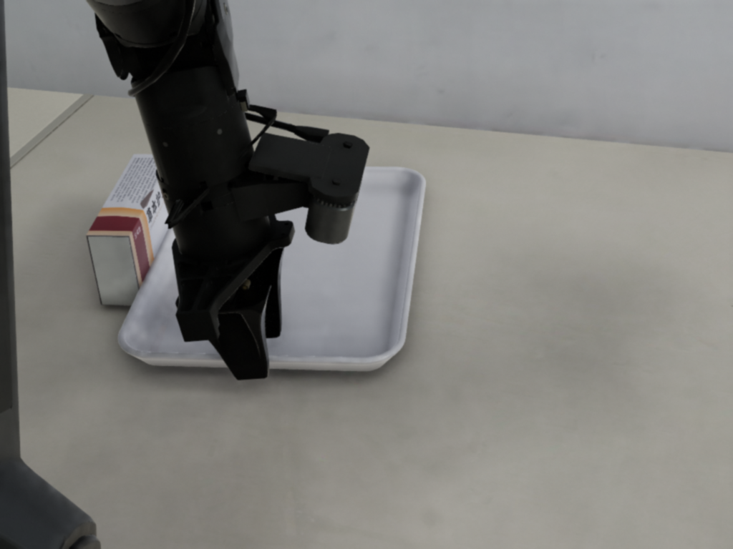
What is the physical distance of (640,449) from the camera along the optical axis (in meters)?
0.689

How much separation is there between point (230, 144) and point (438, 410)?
21.2 cm

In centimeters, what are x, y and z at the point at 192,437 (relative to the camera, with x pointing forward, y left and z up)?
(71.9, 10.7, -10.0)

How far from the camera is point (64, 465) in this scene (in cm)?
70.3

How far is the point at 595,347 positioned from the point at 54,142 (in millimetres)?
553

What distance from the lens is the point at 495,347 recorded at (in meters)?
0.779

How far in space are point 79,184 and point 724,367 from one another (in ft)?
1.811

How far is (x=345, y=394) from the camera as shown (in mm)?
745

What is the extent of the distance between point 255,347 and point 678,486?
0.263 meters

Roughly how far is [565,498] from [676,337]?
6.82 inches

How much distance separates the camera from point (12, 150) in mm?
1059

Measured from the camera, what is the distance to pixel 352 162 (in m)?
0.680

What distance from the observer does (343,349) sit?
0.777m

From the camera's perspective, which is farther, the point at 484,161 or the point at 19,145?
the point at 19,145

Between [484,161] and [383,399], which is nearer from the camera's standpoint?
[383,399]

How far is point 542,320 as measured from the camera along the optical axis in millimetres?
801

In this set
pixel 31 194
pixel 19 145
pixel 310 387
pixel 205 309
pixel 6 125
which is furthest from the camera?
pixel 19 145

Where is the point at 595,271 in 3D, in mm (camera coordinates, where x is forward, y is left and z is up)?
(849, -166, 2)

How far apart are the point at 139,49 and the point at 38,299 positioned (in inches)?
11.87

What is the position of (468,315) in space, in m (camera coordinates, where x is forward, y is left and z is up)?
(0.811, -0.071, -0.029)

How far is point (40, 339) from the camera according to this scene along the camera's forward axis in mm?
812

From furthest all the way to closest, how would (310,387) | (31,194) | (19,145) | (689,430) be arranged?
(19,145) > (31,194) > (310,387) > (689,430)

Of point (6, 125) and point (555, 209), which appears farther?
point (555, 209)
